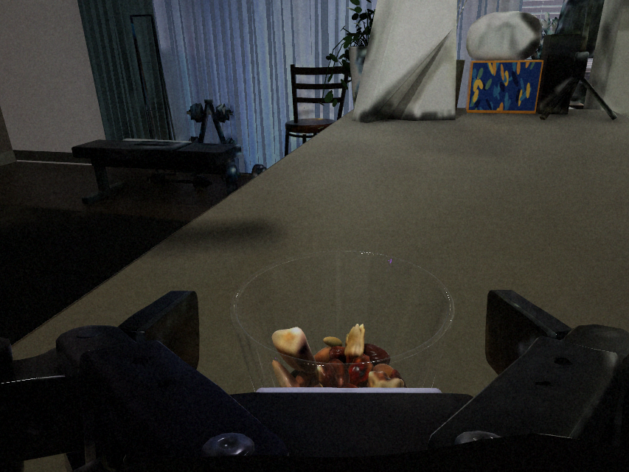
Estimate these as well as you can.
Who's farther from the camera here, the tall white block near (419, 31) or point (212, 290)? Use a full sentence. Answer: Ranking the tall white block near (419, 31) and point (212, 290) by depth, the farther comes out as the tall white block near (419, 31).
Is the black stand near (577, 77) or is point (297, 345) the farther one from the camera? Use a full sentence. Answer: Comparing the black stand near (577, 77) with point (297, 345), the object at greater depth is the black stand near (577, 77).
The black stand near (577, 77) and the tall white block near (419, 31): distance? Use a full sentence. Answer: A string stretched from the black stand near (577, 77) to the tall white block near (419, 31) would measure 37 centimeters.
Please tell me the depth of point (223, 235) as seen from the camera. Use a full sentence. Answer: Point (223, 235) is at a depth of 42 centimeters.
